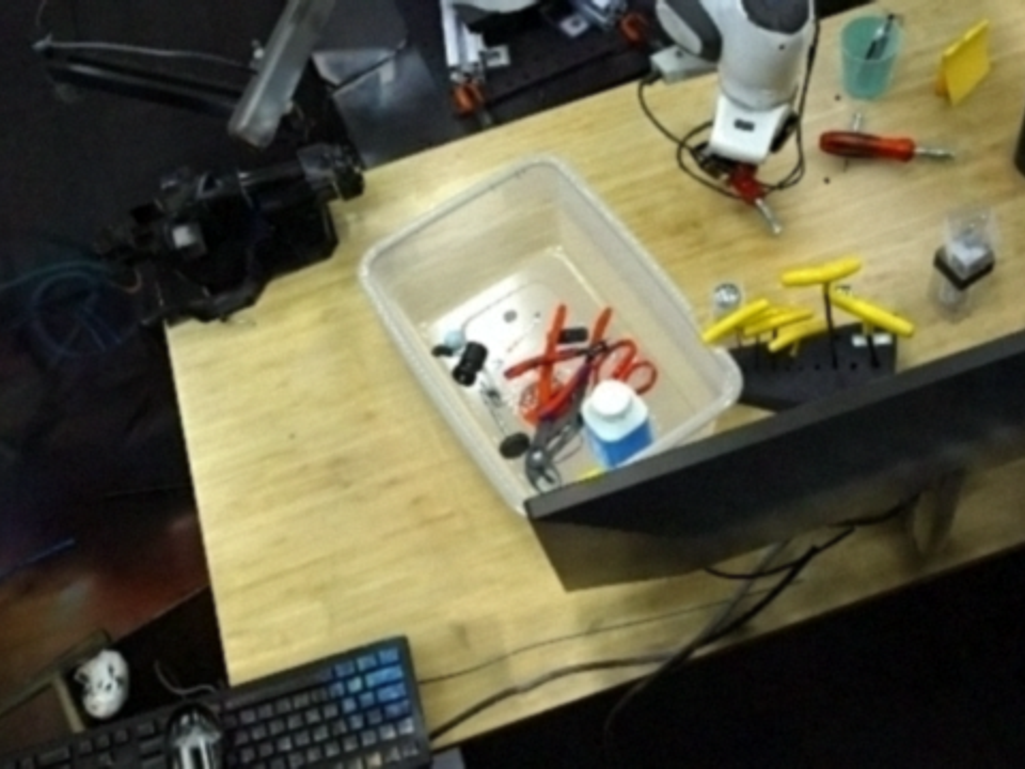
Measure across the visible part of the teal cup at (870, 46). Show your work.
Physical size ≈ 10.0 cm
Endpoints: (870, 15), (870, 97)
Size in the image = 97 − 15 = 82 px
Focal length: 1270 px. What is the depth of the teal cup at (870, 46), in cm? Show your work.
Distance = focal length × physical size / size in the image = 1270 × 10.0 / 82 = 154.9 cm
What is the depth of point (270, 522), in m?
1.438
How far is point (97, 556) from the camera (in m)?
2.329
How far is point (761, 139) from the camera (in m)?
1.338
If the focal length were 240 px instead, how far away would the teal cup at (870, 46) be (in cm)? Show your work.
Distance = focal length × physical size / size in the image = 240 × 10.0 / 82 = 29.3 cm
